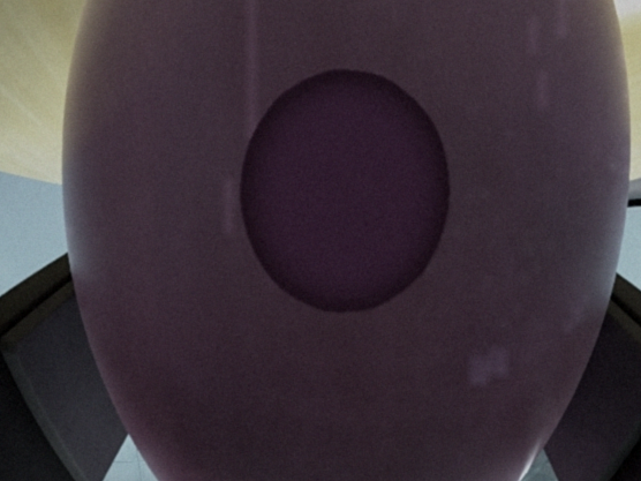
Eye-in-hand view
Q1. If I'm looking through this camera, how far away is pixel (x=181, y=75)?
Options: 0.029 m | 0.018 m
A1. 0.018 m

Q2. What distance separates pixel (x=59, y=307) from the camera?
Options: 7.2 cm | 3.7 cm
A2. 3.7 cm

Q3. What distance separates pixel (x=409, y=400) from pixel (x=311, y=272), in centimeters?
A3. 0.9 cm.

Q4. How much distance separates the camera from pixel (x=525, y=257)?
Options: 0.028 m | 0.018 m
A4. 0.018 m

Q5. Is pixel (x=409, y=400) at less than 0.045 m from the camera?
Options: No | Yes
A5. Yes

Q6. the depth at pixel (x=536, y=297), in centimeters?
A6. 1.9 cm.

